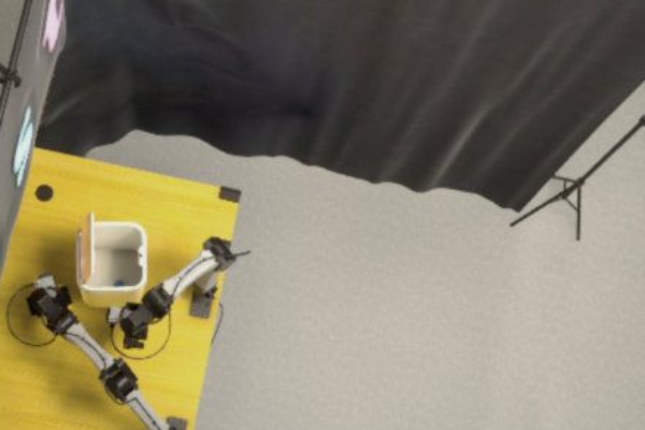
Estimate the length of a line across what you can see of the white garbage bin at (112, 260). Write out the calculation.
Physical size ≈ 21.7 cm
Edges: (76, 259), (146, 259)
Size in pixels = 146 - 76 = 70 px
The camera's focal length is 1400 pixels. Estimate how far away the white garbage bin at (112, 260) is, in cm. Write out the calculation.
Distance from the camera = focal length · physical size / size in pixels = 1400 · 21.7 / 70 = 434.0 cm
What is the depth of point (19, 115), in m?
3.597
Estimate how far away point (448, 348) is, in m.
5.436
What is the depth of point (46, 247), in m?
4.629
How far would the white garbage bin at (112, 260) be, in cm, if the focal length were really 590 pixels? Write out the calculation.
Distance from the camera = focal length · physical size / size in pixels = 590 · 21.7 / 70 = 182.9 cm
